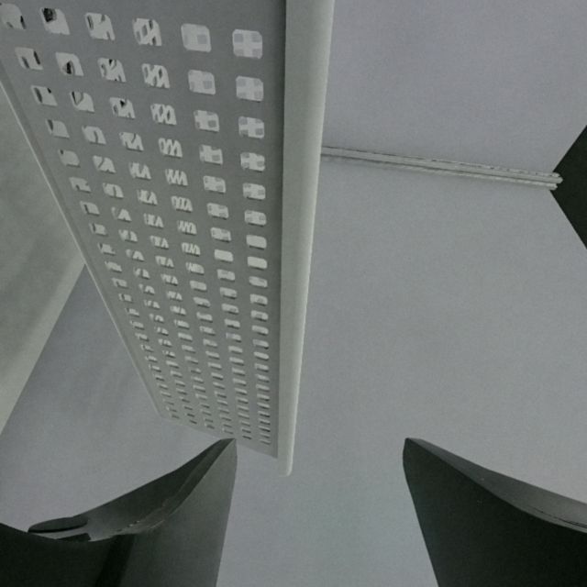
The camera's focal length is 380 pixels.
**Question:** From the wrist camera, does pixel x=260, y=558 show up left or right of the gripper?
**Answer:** left

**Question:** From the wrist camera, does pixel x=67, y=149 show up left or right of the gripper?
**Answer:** left

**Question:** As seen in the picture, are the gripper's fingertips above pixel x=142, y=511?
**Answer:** Yes.

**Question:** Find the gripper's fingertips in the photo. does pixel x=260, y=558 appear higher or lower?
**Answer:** Lower.

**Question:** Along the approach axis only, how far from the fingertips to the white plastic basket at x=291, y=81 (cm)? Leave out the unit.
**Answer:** 2.3

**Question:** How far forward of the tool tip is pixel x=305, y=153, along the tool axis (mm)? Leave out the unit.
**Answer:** 28

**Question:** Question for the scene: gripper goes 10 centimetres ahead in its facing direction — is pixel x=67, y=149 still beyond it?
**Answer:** No.

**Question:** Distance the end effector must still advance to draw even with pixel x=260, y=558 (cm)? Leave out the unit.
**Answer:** 10.9

